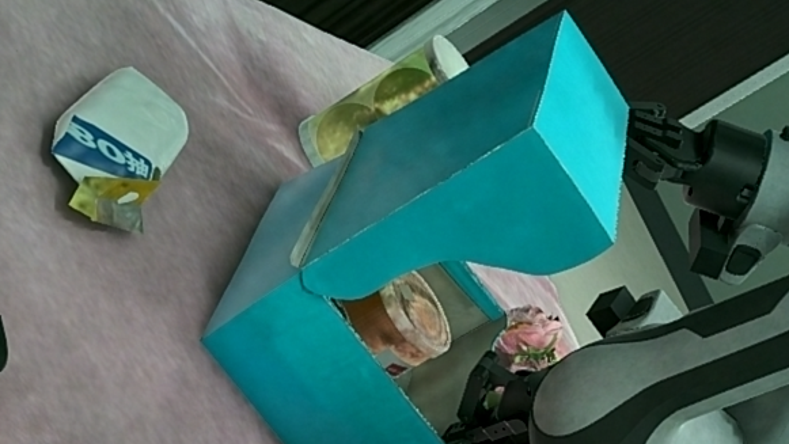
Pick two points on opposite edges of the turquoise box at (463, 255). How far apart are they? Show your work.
True size ≈ 35.7 cm
Endpoints: (263, 418), (627, 123)
Size in pixels = sqrt((627 - 263)^2 + (418 - 123)^2) = 469 px
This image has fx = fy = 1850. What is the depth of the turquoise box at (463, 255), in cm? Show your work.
Distance from the camera = focal length * true size / size in pixels = 1850 * 35.7 / 469 = 140.8 cm
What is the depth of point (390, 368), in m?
1.53
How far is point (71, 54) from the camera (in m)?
1.38
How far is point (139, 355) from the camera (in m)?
1.24
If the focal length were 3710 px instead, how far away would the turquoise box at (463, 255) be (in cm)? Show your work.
Distance from the camera = focal length * true size / size in pixels = 3710 * 35.7 / 469 = 282.4 cm
